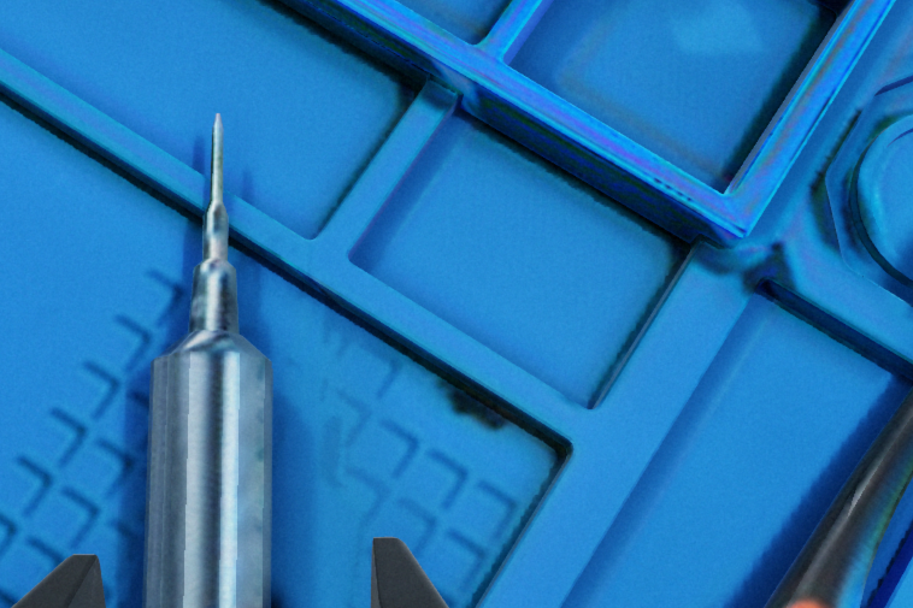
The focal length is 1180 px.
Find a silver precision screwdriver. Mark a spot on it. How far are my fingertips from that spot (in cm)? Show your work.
Where the fingertips would meet: pixel (236, 592), depth ≈ 12.8 cm
Silver precision screwdriver: pixel (188, 545), depth ≈ 14.0 cm
Forward = object depth - fingertip depth = 14.0 - 12.8 = 1.2 cm
Right of the fingertips ≈ -0.7 cm
Down from the fingertips ≈ -0.3 cm
Straight-line distance = √(forward² + right² + down²) = √(1.2² + (-0.7)² + (-0.3)²) = 1.4 cm
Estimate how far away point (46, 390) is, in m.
0.161
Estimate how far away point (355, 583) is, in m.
0.155
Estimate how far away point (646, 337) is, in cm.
15.8
